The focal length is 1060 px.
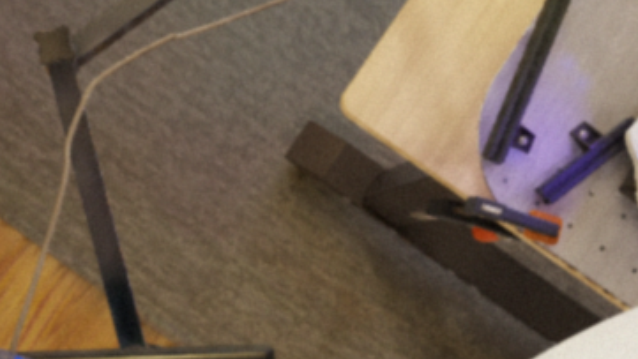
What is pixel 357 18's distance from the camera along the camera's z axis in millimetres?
1881

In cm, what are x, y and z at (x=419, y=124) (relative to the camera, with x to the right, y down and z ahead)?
(10.1, -5.6, 109.6)

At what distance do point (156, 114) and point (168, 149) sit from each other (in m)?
0.065

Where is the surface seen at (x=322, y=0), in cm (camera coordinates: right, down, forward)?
(0.5, -31.3, 187.4)

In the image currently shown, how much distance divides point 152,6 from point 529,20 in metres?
0.497

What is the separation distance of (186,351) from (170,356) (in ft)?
0.038

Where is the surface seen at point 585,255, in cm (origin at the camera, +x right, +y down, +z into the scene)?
(26.8, 7.7, 110.5)

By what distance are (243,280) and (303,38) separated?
0.436 meters

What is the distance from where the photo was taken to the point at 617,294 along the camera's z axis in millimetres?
1106

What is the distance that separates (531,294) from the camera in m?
1.806

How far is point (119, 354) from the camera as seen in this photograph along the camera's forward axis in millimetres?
611

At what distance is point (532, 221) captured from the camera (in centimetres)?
107.4

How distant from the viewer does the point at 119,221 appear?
5.852ft

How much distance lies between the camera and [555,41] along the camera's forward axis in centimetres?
111.9

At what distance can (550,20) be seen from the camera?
1.106 meters

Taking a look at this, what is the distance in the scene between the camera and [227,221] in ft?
5.950

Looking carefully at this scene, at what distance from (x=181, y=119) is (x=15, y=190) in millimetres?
310
